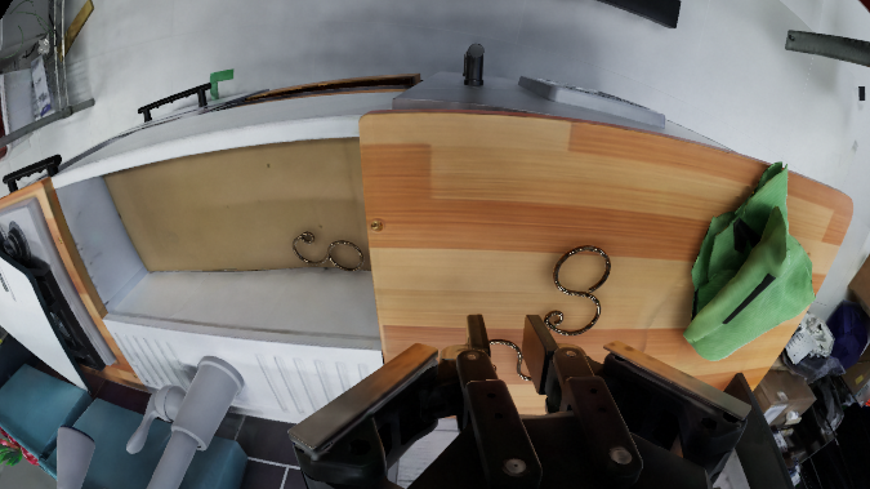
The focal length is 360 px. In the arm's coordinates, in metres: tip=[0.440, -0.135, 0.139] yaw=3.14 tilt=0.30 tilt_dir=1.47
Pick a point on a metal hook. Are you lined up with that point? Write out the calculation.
Metal hook: at (587, 296)
Going straight down, the gripper lands at: (495, 272)
Gap right in the image ~ 0.060 m
Gap up in the image ~ -0.012 m
Image right, in the arm's axes = (cos(yaw), sin(yaw)) = (cos(3.14), sin(3.14)) = (-1.000, 0.002)
Image up, in the arm's axes = (-sin(yaw), cos(yaw)) = (-0.002, -1.000)
Move = gap right * image right + gap up * image up = 0.060 * (-1.000, 0.002) + (-0.012) * (-0.002, -1.000) = (-0.060, 0.012) m
New position = tip + move = (0.440, -0.135) + (-0.060, 0.012) = (0.380, -0.123) m
Length of the move = sqrt((-0.060)**2 + 0.012**2) = 0.061 m
Lined up (within 0.02 m)? 0.061 >= 0.02, so no
